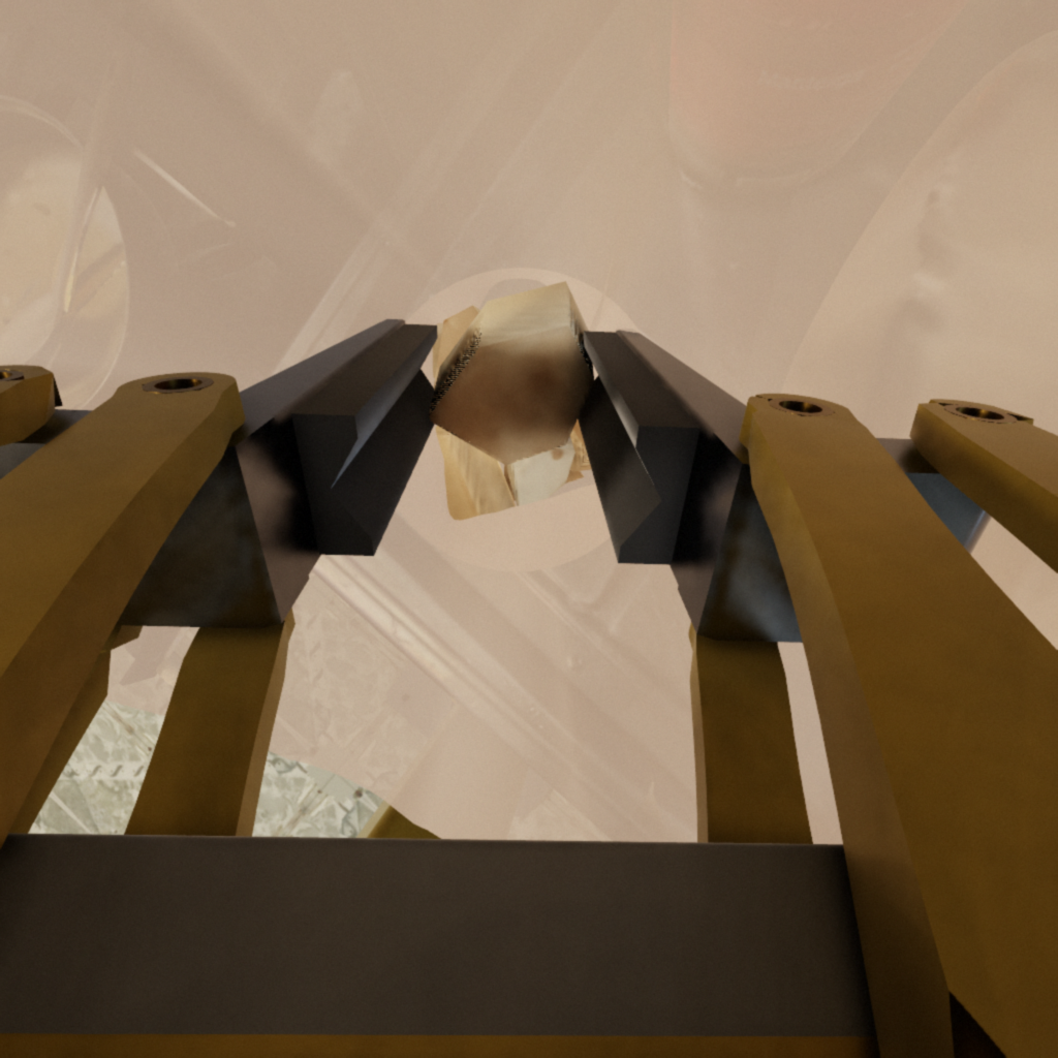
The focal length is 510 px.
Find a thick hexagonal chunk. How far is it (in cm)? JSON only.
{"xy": [509, 404], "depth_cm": 11.4}
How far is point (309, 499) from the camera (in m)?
0.067
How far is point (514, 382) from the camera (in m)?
0.111
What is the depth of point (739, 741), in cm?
4.9
